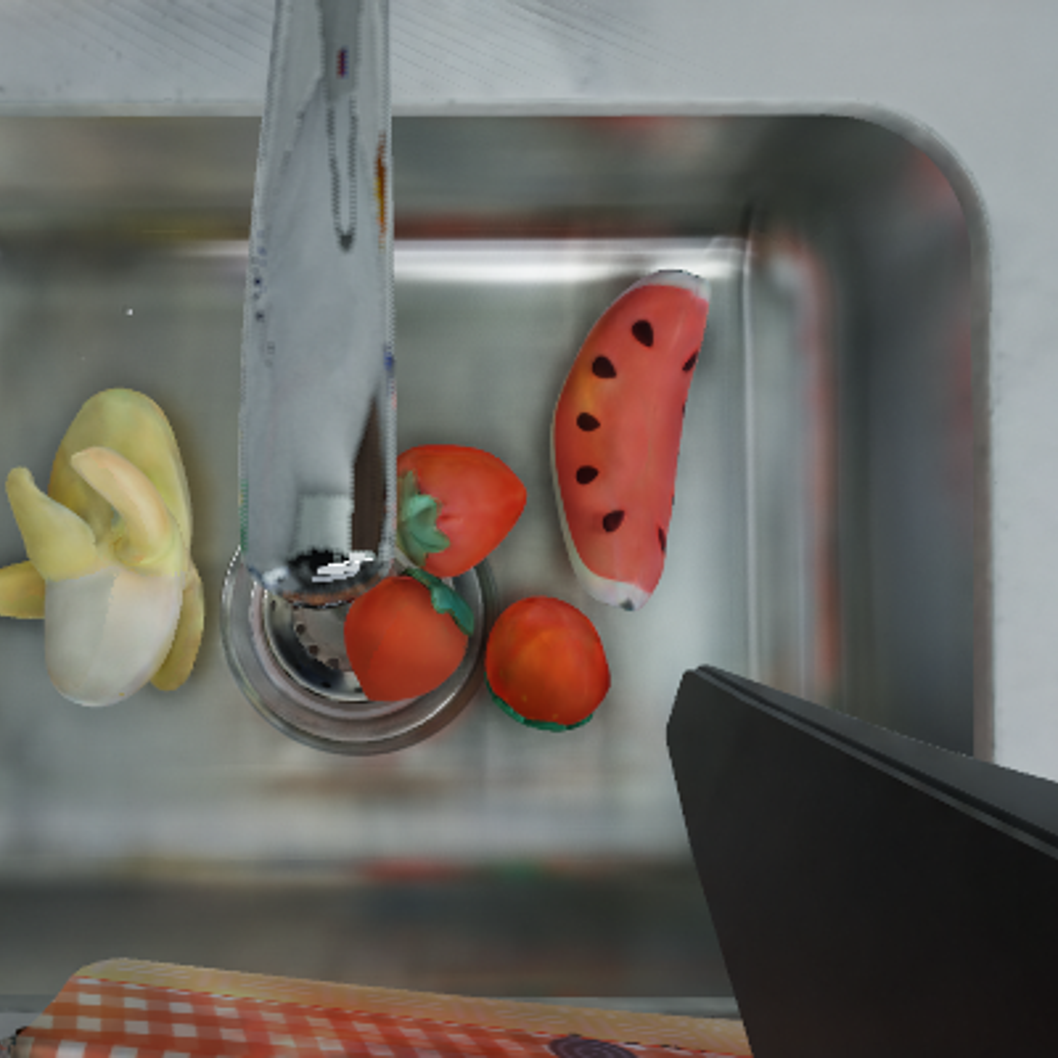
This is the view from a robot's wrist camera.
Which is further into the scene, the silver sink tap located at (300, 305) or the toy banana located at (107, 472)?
toy banana
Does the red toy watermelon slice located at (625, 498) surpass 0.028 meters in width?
Yes.
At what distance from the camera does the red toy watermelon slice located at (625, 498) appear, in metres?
0.42
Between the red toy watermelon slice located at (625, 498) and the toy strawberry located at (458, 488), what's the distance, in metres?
0.06
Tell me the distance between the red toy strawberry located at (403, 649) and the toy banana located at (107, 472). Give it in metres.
0.13
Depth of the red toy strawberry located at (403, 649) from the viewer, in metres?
0.44
